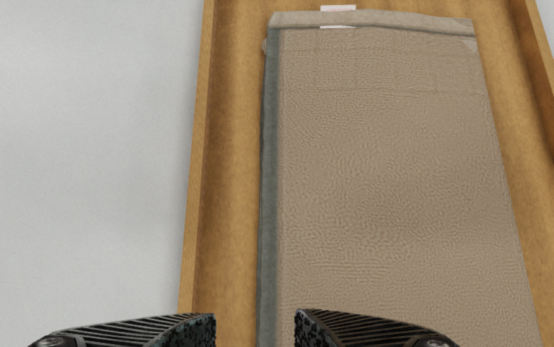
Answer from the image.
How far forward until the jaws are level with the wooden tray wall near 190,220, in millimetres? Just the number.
102
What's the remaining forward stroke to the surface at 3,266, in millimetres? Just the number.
119
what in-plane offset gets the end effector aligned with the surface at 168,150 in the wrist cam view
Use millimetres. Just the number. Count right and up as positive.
-72, +83
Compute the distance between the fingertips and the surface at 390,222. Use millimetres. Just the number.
136
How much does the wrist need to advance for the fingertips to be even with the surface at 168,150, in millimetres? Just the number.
142
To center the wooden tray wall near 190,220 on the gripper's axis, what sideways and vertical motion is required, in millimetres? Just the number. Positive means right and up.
-46, +33
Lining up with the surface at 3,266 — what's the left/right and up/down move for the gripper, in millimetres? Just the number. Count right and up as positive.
-172, +3
